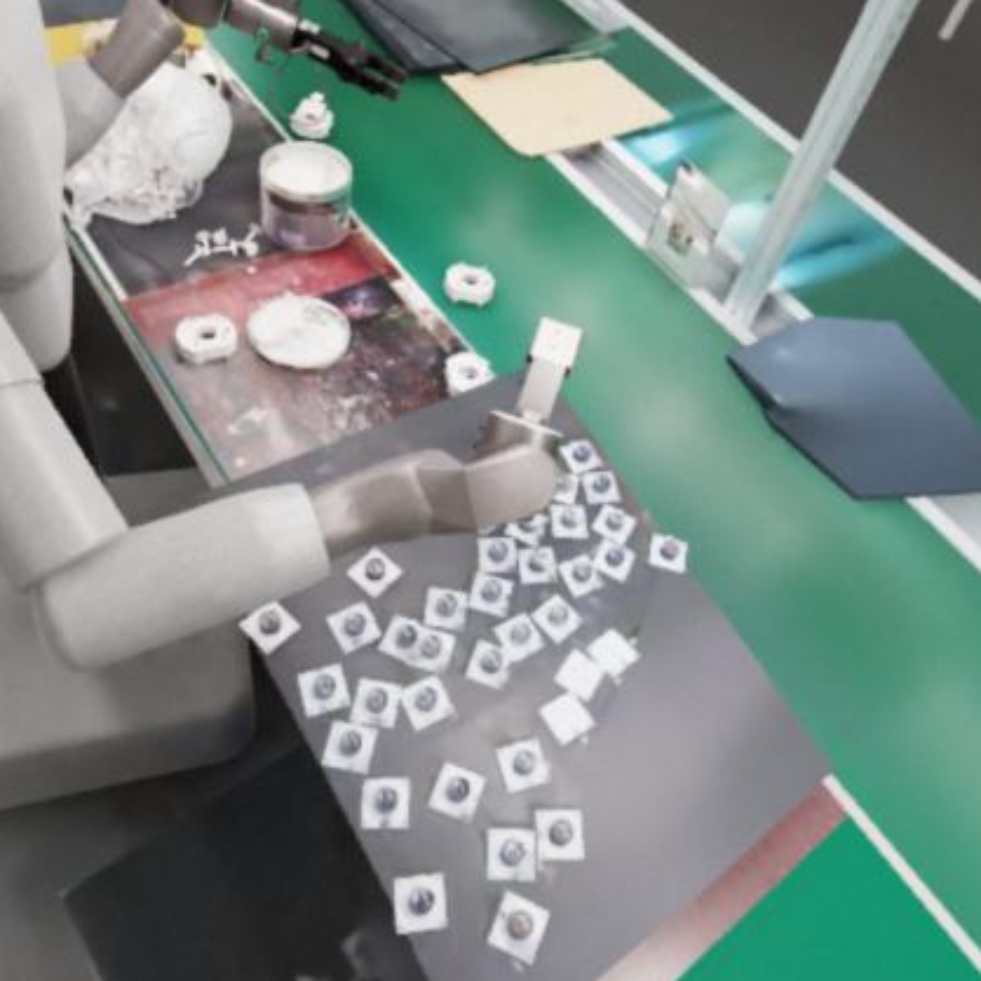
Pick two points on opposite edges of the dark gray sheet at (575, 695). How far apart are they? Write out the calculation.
Actual span ≈ 45.1 cm
Edges: (364, 850), (711, 597)
Span in pixels = √((711 - 364)² + (850 - 597)²) = 429 px
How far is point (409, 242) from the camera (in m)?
1.400
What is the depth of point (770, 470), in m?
1.245
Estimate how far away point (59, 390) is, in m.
1.027
